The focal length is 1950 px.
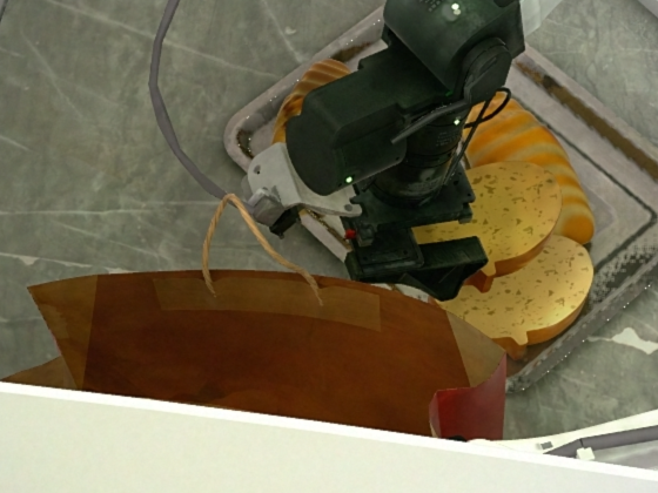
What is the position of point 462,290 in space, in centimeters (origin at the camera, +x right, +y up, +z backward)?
(10.4, -3.4, -151.7)

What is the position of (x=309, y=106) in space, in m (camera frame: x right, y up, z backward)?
(-0.012, 0.090, -1.254)

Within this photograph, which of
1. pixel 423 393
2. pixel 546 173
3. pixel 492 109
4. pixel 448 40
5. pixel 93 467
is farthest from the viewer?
pixel 492 109

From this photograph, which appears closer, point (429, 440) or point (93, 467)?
point (429, 440)

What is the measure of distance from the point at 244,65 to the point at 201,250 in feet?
0.620

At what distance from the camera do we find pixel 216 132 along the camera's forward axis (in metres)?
1.637

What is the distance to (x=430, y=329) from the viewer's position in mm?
1254

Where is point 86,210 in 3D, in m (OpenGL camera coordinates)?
(-0.200, 0.029, -1.602)

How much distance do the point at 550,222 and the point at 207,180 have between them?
0.942 feet

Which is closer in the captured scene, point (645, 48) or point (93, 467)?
point (93, 467)

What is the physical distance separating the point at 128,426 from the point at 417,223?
0.868 meters

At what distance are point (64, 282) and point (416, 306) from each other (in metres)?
0.227

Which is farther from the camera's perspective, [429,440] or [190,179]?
[190,179]

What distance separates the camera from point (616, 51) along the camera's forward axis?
65.40 inches

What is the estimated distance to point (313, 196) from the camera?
1.349 m

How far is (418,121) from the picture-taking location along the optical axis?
1.258 metres

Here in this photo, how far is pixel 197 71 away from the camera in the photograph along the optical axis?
1.672 metres

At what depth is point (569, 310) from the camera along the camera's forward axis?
4.928ft

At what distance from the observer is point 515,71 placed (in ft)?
5.426

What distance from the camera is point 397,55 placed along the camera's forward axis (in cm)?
128.7

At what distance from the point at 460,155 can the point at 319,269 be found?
265 mm

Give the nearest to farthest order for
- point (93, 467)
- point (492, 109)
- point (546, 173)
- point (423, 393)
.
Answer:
point (93, 467)
point (423, 393)
point (546, 173)
point (492, 109)

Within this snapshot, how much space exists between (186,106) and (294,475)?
3.768 feet
